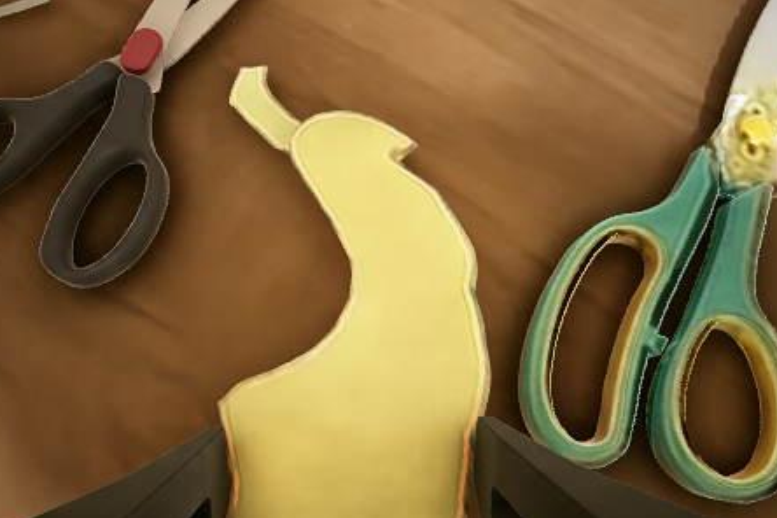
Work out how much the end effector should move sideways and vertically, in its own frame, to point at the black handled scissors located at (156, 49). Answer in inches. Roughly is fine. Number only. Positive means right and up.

-2, 3

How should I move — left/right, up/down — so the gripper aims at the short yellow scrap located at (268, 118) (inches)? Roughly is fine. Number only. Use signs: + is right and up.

-1, 2

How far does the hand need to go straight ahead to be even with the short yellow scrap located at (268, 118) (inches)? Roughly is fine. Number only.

3

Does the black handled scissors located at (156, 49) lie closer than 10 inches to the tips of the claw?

yes

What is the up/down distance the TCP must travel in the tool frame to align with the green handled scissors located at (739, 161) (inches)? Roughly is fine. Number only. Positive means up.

2

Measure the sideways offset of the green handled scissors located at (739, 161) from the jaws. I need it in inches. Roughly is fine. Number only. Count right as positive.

5

